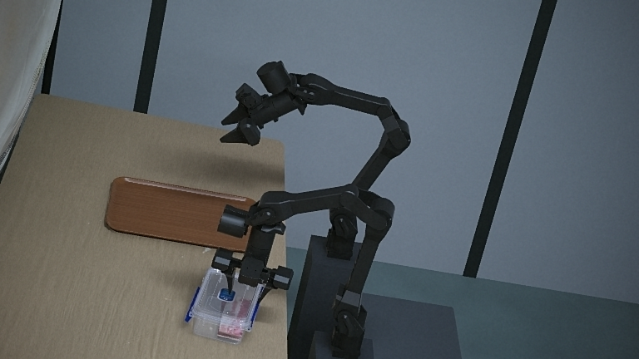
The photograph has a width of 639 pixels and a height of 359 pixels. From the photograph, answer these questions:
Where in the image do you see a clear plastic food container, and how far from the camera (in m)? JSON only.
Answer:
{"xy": [200, 323], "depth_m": 4.053}

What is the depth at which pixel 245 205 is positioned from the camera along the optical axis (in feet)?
15.221

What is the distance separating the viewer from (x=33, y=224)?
435.3 cm

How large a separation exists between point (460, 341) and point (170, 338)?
5.952ft

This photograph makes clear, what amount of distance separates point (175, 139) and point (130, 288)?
79.1cm

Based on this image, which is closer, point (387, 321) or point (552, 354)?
point (387, 321)

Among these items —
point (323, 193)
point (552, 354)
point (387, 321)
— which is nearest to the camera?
point (323, 193)

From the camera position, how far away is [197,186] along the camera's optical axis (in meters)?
4.685

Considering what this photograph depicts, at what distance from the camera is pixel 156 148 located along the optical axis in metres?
4.822

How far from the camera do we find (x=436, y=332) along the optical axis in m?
4.468

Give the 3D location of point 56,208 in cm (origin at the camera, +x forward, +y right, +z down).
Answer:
(444.3, -66.3, 7.2)

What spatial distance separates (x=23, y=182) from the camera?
14.829ft

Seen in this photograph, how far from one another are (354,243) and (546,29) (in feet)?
4.379

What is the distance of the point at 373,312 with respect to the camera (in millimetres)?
4490

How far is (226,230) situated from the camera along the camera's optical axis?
4.012 metres

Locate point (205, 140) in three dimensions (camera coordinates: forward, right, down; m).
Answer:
(4.921, -0.319, -0.110)

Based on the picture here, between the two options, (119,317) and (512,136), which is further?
(512,136)

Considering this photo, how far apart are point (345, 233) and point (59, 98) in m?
1.012
